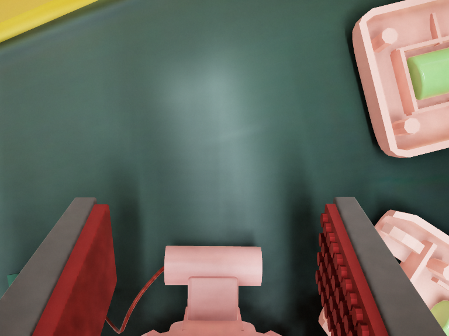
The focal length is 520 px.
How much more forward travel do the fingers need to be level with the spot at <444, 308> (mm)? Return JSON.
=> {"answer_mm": 28}
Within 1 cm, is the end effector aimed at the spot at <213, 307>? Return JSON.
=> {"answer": false}
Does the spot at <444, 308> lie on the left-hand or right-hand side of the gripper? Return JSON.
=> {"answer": "right"}
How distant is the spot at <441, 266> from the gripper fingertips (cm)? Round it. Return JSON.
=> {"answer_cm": 8}
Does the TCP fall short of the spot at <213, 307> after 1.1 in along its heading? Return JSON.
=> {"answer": false}
